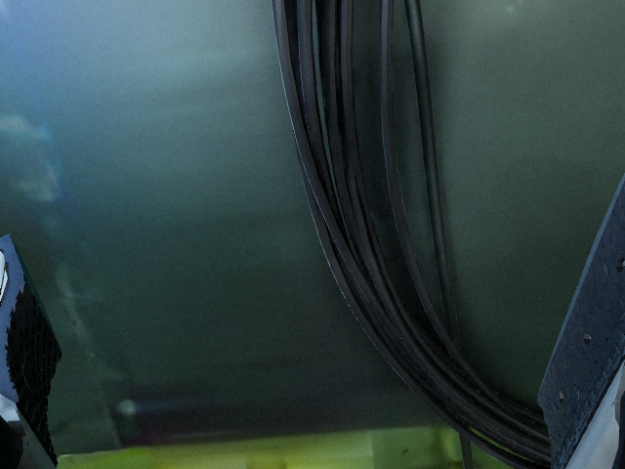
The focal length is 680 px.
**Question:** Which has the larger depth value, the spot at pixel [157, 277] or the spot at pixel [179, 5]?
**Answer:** the spot at pixel [157, 277]

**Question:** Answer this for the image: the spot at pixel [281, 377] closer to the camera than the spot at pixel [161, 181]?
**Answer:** nope

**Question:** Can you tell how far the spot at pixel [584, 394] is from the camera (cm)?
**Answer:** around 11.1 cm

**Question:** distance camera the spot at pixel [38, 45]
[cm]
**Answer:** around 18.9 cm

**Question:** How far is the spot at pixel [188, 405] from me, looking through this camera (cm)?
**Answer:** around 26.5 cm

